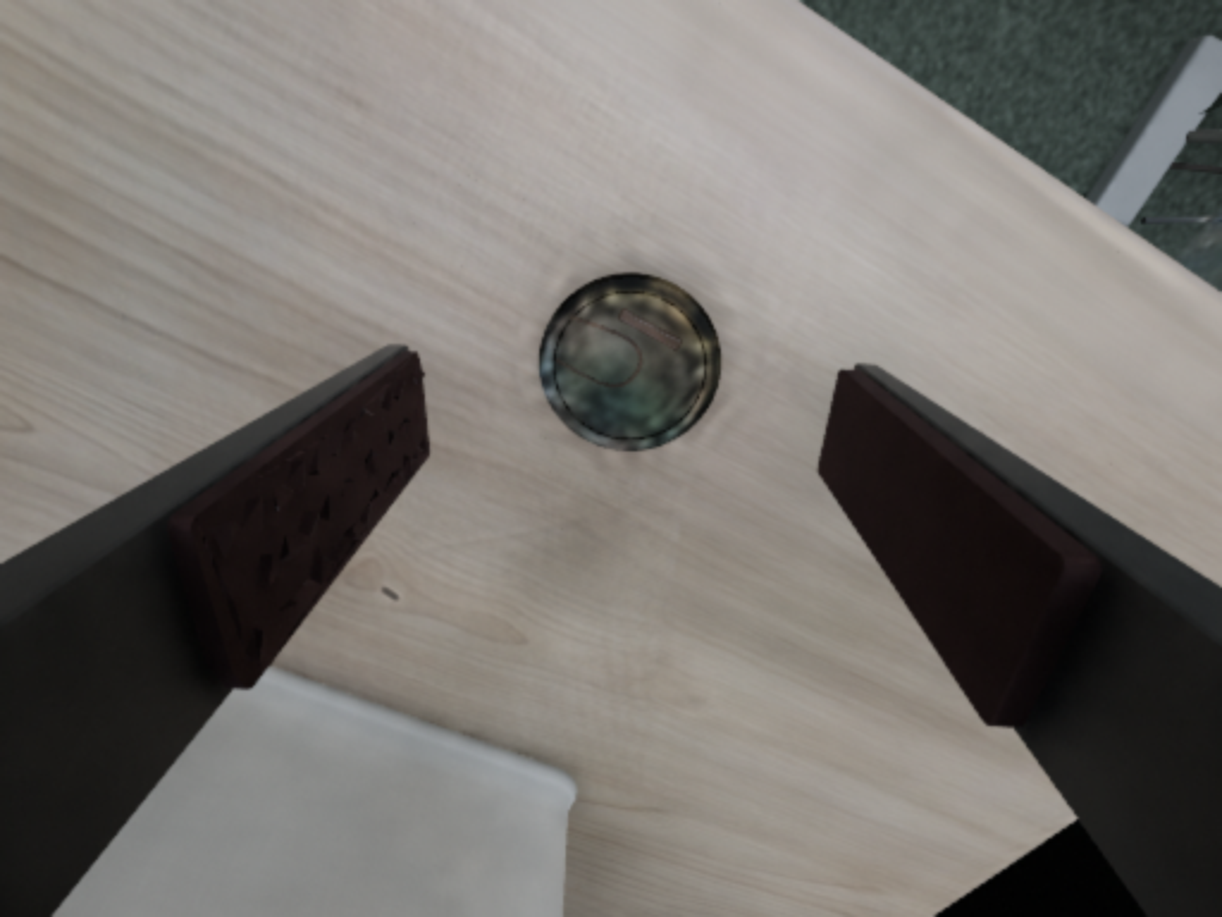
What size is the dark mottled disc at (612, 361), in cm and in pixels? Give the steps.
Real size ≈ 4.8 cm
Opposite edges: (539, 361), (720, 361)
Size in the image = 720 − 539 = 181 px
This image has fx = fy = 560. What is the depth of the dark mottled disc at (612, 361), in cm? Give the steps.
Distance from the camera = focal length × real size / size in the image = 560 × 4.8 / 181 = 14.9 cm
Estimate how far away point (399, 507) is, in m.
0.173
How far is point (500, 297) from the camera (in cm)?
14.4
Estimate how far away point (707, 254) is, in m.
0.138
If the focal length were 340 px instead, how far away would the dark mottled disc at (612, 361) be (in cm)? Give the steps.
Distance from the camera = focal length × real size / size in the image = 340 × 4.8 / 181 = 9.0 cm
